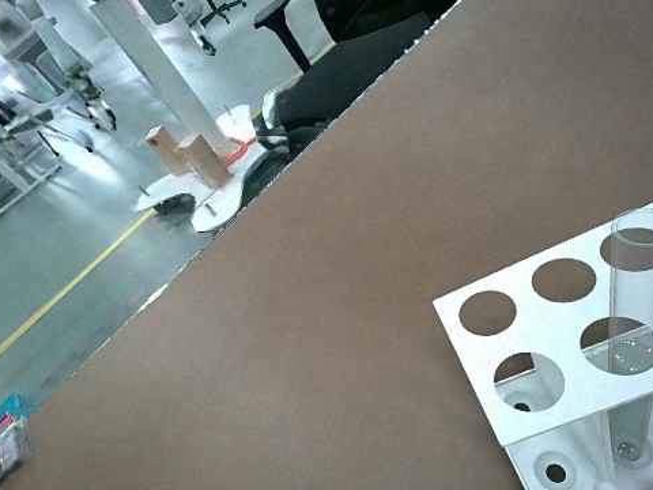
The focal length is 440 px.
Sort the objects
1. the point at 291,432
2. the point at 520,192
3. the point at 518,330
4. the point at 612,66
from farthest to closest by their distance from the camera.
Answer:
the point at 612,66, the point at 520,192, the point at 291,432, the point at 518,330

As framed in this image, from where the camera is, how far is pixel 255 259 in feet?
1.469

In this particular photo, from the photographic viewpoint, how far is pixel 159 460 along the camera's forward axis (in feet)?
1.091

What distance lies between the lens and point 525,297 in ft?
0.605

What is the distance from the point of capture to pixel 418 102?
1.665ft

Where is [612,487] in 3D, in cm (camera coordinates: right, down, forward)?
(9.5, 8.1, 14.9)

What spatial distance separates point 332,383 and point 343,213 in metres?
0.179

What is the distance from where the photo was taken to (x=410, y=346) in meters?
0.304

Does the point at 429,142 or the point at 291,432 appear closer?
the point at 291,432

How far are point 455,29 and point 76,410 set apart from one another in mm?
630

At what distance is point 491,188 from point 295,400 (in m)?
0.232

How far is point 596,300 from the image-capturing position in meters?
0.170

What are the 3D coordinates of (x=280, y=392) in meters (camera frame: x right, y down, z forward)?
(-0.034, 0.110, 0.326)

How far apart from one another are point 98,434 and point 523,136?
1.502ft

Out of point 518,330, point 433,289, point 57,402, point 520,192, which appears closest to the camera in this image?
point 518,330

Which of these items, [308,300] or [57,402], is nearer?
[308,300]

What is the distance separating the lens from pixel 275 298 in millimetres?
395

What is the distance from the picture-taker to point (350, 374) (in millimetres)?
310

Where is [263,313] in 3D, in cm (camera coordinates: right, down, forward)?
(-5.7, 6.1, 39.0)

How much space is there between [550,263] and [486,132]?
168mm

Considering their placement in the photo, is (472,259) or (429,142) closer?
(472,259)

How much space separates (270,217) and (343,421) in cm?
25.8

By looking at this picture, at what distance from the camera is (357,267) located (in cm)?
37.7
